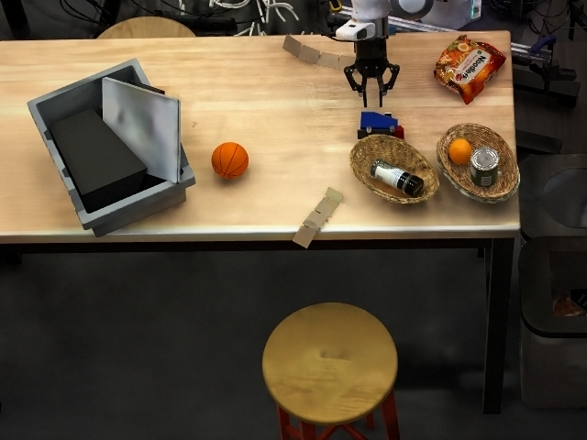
Please give distance of the flat grey panel near (158, 113) from the black trash bin near (541, 289). [m] Tell me briefly.
=> Estimated: 1.14 m.
What depth would a depth sensor at the camera report for the grey plastic bin near (49, 111), in m? Tell me briefly.
=> About 4.01 m.
How far does the black trash bin near (541, 289) lie from the point of view of this shot, in m? Tell me briefly.
=> Depth: 4.31 m.
How far is the stool near (320, 363) from me, looking through this camera, in m? Tell me briefly.
=> Looks like 4.07 m.
How far is the surface at (208, 216) from where the picture was taken, in m? Tell me briefly.
=> Approximately 3.97 m.
Compare the depth of the brown paper near (308, 56) and the surface at (57, 370). Which is farther? Tell me briefly.
=> Probably the surface at (57, 370).
What is the direct line distance between the stool near (320, 363) and the can near (487, 173), in m? Tell me briefly.
=> About 0.63 m, straight-line.
